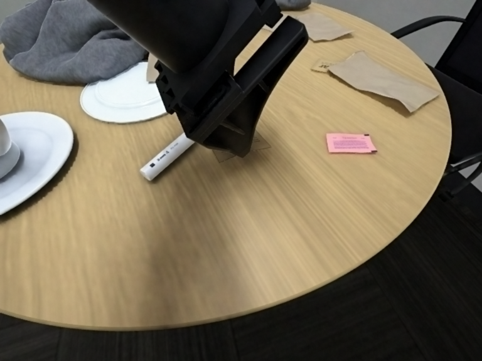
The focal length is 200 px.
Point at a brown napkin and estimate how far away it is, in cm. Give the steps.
Position in the image: (406, 88)
Edge pixels: (343, 60), (422, 104)
Apparent size = √((422 - 343)² + (104 - 60)²) = 90 px
Actual size ≈ 15.9 cm
Depth = focal length · actual size / apparent size = 200 · 15.9 / 90 = 35.3 cm
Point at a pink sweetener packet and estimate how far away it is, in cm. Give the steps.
Position in the image: (338, 144)
Edge pixels: (327, 142), (372, 143)
Apparent size = √((372 - 327)² + (143 - 142)²) = 45 px
Actual size ≈ 5.9 cm
Depth = focal length · actual size / apparent size = 200 · 5.9 / 45 = 26.2 cm
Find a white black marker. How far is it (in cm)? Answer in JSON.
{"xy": [164, 162], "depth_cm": 23.8}
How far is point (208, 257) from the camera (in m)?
0.189
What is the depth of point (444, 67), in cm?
85.6
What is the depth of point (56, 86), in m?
0.355
